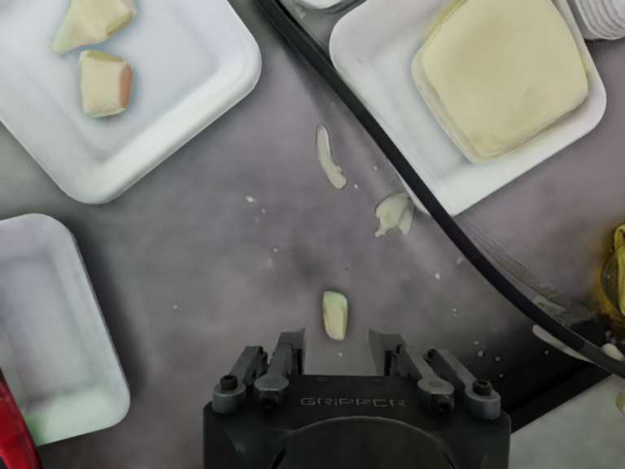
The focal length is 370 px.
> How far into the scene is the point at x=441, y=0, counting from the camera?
Roughly 23.7 cm.
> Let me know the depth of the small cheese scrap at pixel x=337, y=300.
Roughly 26.4 cm.
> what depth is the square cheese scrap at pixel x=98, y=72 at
Roughly 22.5 cm.
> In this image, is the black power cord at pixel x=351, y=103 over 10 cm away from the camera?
Yes.
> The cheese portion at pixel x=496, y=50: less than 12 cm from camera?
No.
